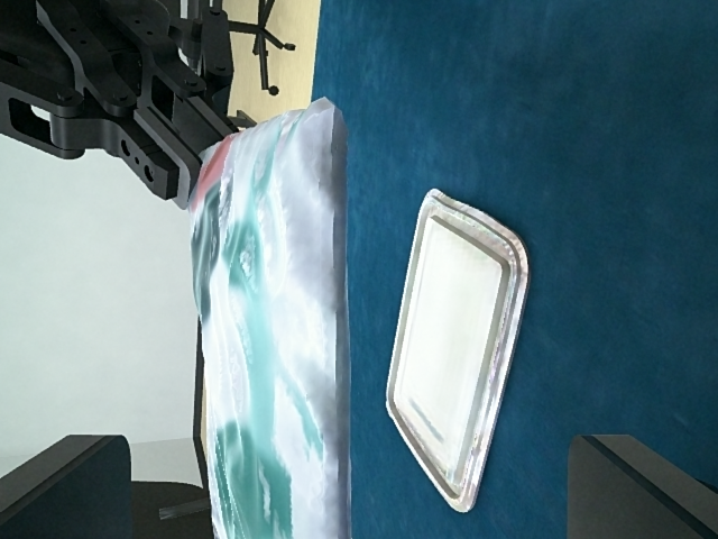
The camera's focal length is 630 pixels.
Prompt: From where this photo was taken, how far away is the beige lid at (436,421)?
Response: 0.398 m.

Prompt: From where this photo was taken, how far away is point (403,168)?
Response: 0.452 m.

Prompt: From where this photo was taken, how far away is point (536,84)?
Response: 0.312 m.

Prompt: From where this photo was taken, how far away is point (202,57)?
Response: 0.285 m.

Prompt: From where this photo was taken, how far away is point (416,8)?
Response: 0.430 m.

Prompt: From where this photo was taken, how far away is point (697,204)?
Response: 0.228 m.

